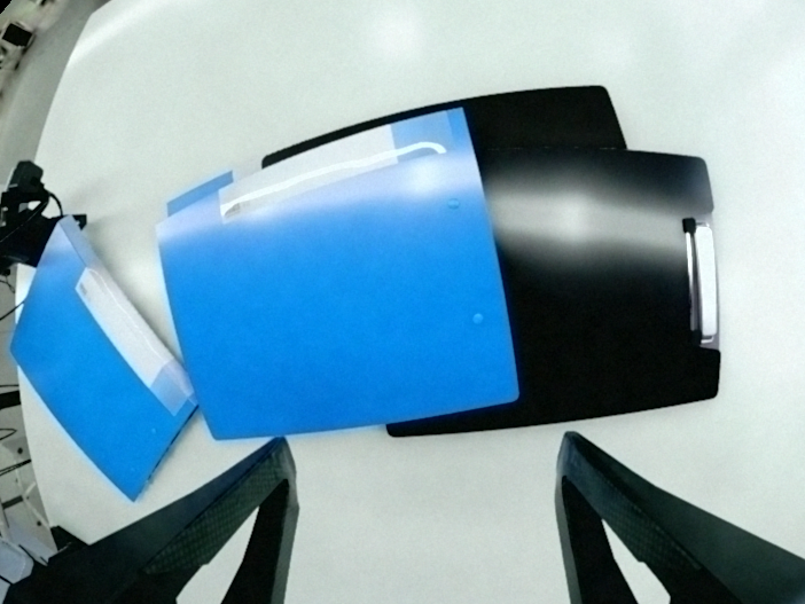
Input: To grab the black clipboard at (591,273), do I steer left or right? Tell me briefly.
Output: I'd say right.
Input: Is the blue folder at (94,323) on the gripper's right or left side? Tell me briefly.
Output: From what I can see, left.
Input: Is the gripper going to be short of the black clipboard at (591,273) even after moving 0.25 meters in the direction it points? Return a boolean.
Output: False
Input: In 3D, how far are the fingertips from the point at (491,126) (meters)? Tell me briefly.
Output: I'd put it at 0.274 meters.
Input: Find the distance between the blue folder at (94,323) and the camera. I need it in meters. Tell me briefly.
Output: Roughly 0.303 meters from the viewpoint.
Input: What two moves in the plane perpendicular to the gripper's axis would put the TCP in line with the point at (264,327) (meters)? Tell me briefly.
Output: Shift 0.134 meters left and 0.055 meters down.
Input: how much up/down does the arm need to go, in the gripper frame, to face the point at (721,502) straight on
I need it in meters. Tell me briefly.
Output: It's 0.219 meters down.
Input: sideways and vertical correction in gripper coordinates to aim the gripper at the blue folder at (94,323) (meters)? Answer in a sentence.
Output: It's 0.371 meters left and 0.050 meters down in the gripper's frame.
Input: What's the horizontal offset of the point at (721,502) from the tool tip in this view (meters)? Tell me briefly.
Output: I'd say 0.322 meters right.
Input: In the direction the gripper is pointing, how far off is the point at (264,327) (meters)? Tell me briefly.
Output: Roughly 0.195 meters ahead of the tips.
